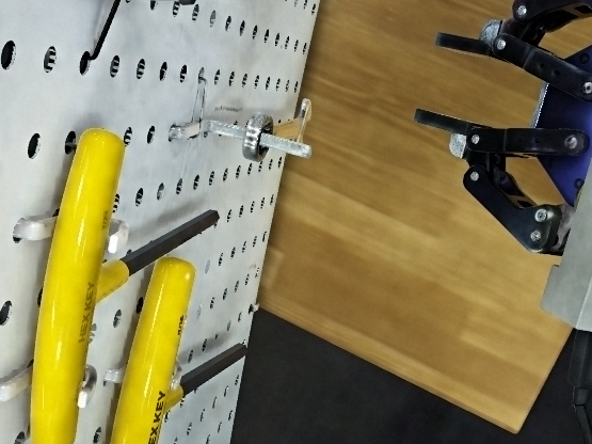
What's the depth of point x=140, y=117 in this frame? Measure in mm. -> Roughly 355 mm from the viewpoint.
Range to the small wrench at x=252, y=132? Measure in mm. -> Maybe 424 mm.
Could you check which is nearer to the camera, point x=344, y=72 or point x=32, y=401? -> The nearer one is point x=32, y=401.
I'd like to know the distance between the small wrench at x=252, y=132 and point x=99, y=203. Measure in mm. -> Approximately 154 mm.
which one closer to camera, point x=336, y=72 or point x=99, y=203? -> Point x=99, y=203 sits closer.
Estimate depth: point x=323, y=139. Measure in mm. -> The depth is 632 mm.
